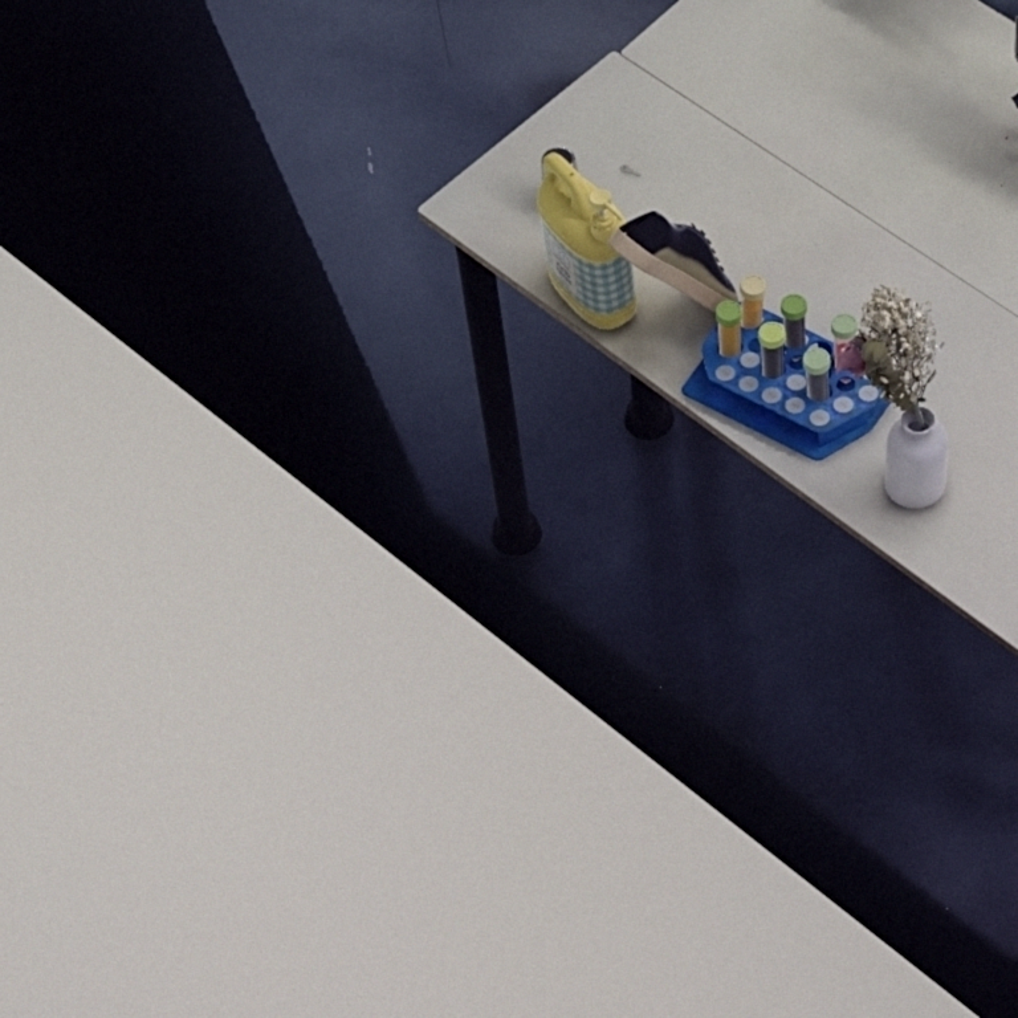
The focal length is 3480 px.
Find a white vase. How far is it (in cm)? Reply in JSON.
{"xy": [927, 463], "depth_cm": 429.7}
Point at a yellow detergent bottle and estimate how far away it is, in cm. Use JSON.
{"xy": [593, 276], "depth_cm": 449.6}
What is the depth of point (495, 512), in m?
5.364
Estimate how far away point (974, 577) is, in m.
4.309
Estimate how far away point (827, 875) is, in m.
4.937
